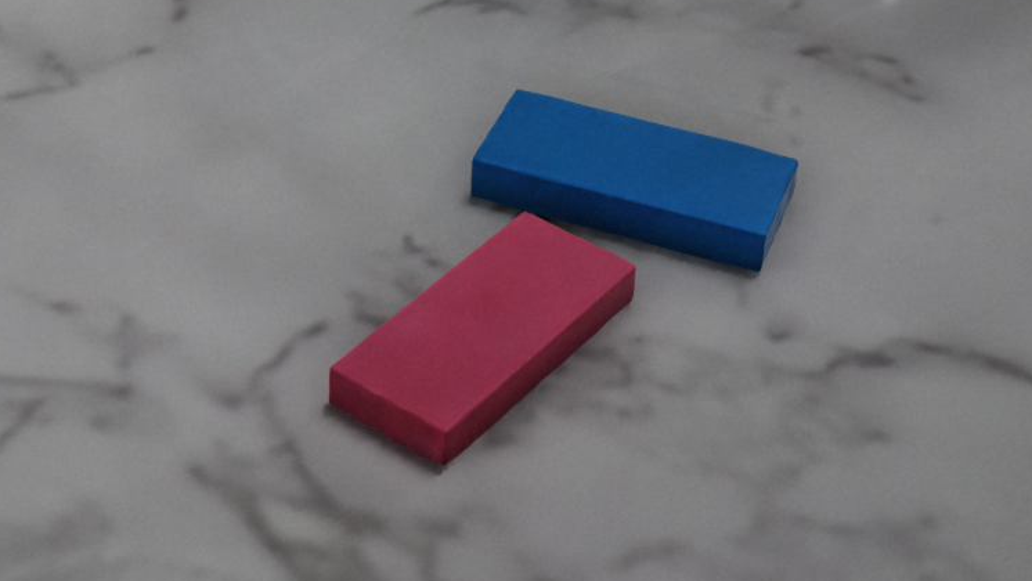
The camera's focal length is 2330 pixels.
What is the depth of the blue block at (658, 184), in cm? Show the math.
Actual size ≈ 4.4 cm
Edges: (483, 141), (782, 216)
Apparent size = √((782 − 483)² + (216 − 141)²) = 308 px
Distance from the camera = focal length × actual size / apparent size = 2330 × 4.4 / 308 = 33.3 cm
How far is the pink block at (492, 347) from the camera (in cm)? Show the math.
Actual size ≈ 2.0 cm
Edges: (435, 281), (530, 391)
Apparent size = √((530 − 435)² + (391 − 281)²) = 145 px
Distance from the camera = focal length × actual size / apparent size = 2330 × 2.0 / 145 = 32.1 cm
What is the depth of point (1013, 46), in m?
0.374
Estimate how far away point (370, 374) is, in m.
0.296
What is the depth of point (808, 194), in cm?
34.0
